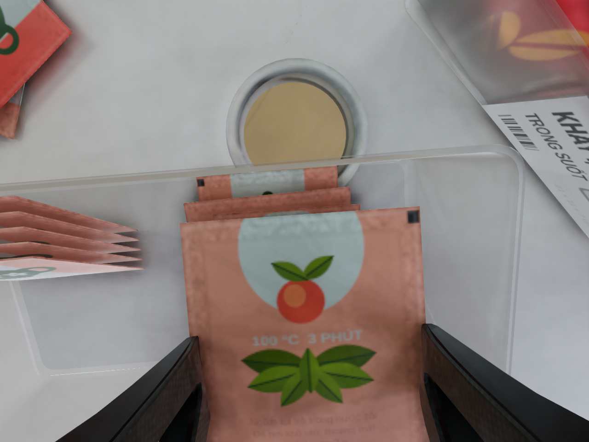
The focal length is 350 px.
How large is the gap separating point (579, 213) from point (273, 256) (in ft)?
0.495

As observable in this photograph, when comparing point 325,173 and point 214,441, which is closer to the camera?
point 214,441

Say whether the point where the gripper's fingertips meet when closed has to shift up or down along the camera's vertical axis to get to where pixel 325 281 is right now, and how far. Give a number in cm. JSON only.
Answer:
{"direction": "up", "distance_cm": 2.0}

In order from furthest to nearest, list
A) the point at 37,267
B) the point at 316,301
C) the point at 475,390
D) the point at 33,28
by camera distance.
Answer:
the point at 33,28
the point at 37,267
the point at 316,301
the point at 475,390

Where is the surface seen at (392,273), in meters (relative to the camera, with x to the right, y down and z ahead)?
(0.026, 0.014, 0.095)

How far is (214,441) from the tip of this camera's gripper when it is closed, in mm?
37

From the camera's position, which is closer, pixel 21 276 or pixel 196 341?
pixel 196 341

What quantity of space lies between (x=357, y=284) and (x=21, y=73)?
0.528ft

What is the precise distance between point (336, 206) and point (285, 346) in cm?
7.5

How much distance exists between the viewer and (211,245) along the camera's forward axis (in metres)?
0.095

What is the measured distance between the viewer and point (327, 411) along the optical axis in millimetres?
95

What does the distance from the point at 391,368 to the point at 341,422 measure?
0.020 metres

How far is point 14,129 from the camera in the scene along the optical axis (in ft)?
0.513

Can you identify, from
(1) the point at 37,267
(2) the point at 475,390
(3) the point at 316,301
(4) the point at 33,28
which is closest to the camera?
(2) the point at 475,390

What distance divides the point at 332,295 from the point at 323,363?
0.018m

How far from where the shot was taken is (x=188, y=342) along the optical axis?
0.094 metres

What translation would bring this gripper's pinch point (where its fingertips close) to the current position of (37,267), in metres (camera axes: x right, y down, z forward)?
(-0.090, -0.020, 0.020)

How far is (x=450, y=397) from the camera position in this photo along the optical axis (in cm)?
7.5

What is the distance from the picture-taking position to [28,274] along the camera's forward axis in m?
0.126

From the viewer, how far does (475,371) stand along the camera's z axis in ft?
0.230

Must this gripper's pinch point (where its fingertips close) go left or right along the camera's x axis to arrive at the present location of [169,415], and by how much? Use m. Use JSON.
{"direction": "left", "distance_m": 0.030}

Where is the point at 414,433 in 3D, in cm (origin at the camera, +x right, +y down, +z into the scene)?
(3.3, 5.9, 9.7)

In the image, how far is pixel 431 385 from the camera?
0.300 ft

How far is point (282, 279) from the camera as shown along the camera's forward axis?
94 mm

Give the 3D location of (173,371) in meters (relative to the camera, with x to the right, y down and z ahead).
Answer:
(-0.027, 0.033, 0.077)
